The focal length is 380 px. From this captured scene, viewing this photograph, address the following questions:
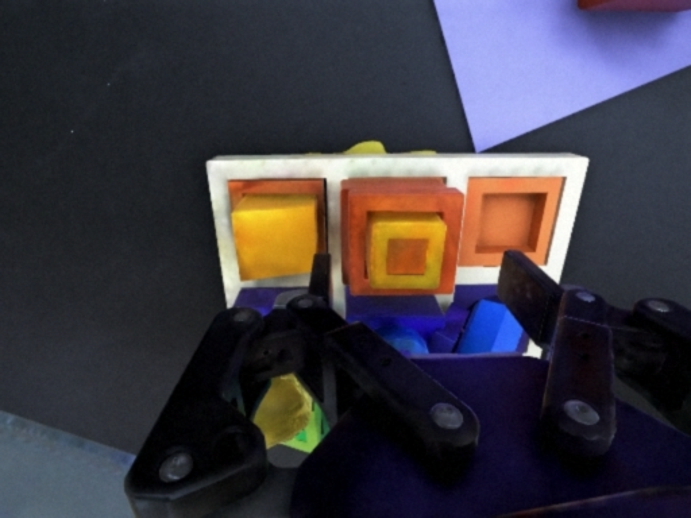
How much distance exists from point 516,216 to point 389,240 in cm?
10.2

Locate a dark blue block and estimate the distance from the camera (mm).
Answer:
(439,343), 208 mm

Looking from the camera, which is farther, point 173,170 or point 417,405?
point 173,170

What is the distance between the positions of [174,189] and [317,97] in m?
0.102

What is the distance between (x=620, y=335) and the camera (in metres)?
0.113

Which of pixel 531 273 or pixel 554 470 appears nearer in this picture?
pixel 554 470

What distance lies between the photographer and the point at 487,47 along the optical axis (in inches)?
7.88

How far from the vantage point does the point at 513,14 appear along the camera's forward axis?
194 mm

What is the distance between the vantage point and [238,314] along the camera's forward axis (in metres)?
0.111

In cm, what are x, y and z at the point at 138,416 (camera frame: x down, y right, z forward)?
(12.5, -16.5, 30.3)

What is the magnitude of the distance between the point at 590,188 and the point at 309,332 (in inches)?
8.50

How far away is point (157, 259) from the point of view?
24.9 centimetres

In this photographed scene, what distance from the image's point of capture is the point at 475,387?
0.087 m

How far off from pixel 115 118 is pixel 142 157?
2.4cm

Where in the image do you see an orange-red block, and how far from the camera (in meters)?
(350, 184), 0.200 meters

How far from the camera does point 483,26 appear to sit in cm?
19.6

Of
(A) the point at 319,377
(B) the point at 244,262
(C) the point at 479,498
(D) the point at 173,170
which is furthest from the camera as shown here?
(D) the point at 173,170

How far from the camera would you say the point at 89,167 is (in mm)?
224

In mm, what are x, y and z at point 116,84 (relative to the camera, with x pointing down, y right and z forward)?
(-95, -124, 206)
